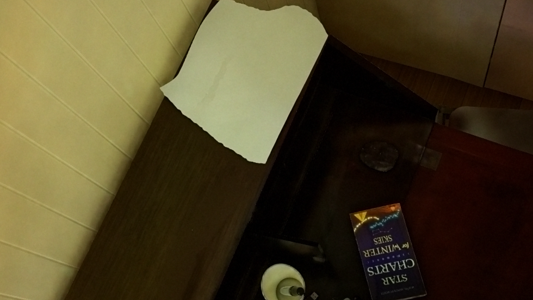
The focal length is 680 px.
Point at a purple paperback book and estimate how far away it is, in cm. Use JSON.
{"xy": [384, 265], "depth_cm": 139.2}
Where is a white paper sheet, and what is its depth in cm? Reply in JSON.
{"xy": [224, 79], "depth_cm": 139.7}
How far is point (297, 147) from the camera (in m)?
1.565
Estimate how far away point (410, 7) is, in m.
2.035
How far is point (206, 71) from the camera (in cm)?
141.6
